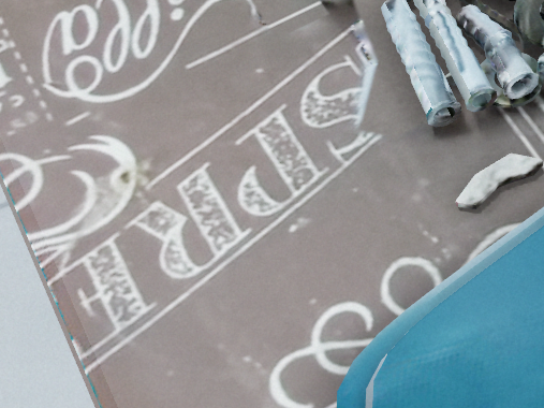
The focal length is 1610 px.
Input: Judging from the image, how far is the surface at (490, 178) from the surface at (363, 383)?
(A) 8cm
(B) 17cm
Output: A
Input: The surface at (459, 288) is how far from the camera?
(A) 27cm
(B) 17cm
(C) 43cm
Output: C
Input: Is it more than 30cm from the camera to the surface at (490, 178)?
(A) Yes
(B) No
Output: A
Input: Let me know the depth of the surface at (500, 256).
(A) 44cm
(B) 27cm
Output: A
